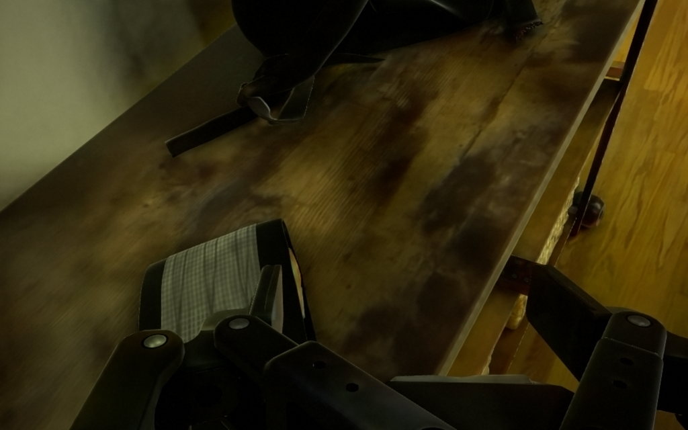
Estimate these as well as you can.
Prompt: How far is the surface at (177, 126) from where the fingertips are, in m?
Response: Distance is 0.281 m.

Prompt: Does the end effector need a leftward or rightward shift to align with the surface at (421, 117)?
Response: Going by the photo, right.

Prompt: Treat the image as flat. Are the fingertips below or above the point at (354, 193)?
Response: In the image, the fingertips are below the point at (354, 193).

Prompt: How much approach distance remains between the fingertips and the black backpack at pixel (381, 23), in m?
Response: Close to 0.237 m.

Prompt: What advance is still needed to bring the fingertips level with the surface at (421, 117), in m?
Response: Approx. 0.171 m.

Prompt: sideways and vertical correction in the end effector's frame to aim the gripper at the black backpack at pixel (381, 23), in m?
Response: Move 0.019 m right and 0.116 m up.

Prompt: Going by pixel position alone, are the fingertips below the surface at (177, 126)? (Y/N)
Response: Y.

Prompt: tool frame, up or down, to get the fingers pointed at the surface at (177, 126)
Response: Move up.

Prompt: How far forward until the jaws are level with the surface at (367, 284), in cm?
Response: 6.9 cm.

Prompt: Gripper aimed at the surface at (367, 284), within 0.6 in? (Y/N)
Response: N.

